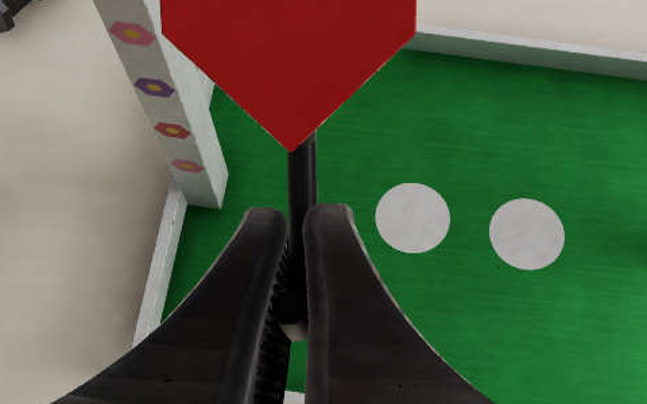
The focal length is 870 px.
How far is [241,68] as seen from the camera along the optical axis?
0.113 metres

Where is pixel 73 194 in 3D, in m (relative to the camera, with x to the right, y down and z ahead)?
(-0.104, -0.003, 0.362)

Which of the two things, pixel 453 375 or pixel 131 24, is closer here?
pixel 453 375

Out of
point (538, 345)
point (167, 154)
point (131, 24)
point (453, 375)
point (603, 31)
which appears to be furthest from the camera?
point (603, 31)

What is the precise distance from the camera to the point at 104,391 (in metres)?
0.085

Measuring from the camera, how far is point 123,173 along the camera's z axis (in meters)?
0.365

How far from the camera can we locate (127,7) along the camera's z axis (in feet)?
0.702

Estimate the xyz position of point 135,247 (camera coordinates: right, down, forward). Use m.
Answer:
(-0.076, 0.018, 0.354)

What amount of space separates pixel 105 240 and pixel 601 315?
19.9 centimetres

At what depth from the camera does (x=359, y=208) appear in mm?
350

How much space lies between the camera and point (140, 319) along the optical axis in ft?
1.051

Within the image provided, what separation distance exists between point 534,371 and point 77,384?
174mm

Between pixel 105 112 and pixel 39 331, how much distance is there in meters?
0.097

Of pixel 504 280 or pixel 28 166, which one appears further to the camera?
pixel 28 166

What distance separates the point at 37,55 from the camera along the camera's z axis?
1.263 feet

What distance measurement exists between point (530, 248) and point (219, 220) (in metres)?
0.125

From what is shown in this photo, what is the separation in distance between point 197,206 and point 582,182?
0.158m

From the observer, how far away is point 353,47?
0.112m

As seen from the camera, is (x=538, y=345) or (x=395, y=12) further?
(x=538, y=345)

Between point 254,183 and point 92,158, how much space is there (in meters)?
0.071

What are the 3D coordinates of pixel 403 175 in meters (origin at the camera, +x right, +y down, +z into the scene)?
(0.033, -0.011, 0.355)

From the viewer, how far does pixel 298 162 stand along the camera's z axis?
0.452 ft

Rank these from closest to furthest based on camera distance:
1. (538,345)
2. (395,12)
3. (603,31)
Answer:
1. (395,12)
2. (538,345)
3. (603,31)
